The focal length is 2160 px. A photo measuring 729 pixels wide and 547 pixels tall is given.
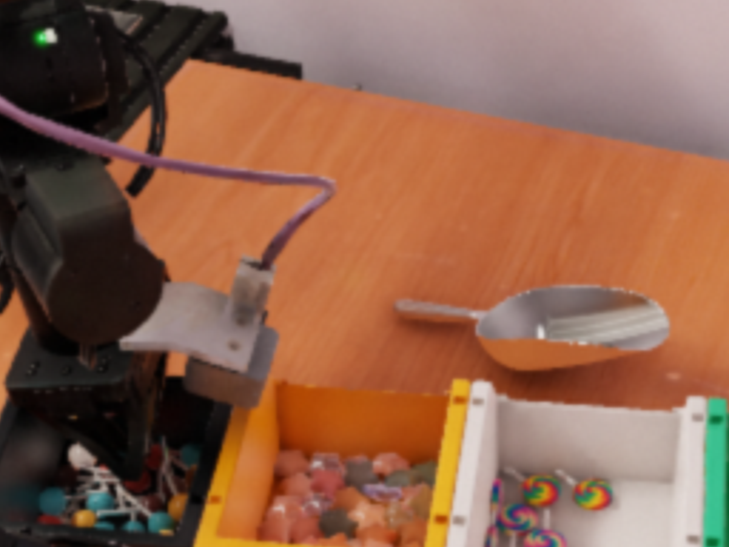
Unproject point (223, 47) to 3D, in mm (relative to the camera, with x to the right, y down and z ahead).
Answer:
(-104, -167, 1595)

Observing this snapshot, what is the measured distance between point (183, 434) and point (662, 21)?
0.47 metres

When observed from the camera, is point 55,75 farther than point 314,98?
No

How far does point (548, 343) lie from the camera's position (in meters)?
1.21

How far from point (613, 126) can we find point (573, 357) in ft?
1.15

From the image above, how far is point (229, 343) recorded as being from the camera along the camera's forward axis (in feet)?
3.56

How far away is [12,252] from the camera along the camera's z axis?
1.06m

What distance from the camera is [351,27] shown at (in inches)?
61.43

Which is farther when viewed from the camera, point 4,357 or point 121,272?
point 4,357

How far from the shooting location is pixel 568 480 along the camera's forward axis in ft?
3.85

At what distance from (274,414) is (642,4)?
44.4cm

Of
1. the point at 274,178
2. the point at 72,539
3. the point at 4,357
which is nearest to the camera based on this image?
the point at 72,539

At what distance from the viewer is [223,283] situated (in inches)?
52.65

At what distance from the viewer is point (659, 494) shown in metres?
1.17

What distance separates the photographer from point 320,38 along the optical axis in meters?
1.58

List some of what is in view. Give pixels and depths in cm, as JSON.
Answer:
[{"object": "silver metal scoop", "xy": [568, 334], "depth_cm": 126.5}]

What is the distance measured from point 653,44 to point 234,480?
0.54m

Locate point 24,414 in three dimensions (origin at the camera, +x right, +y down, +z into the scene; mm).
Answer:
(-179, 74, 1133)
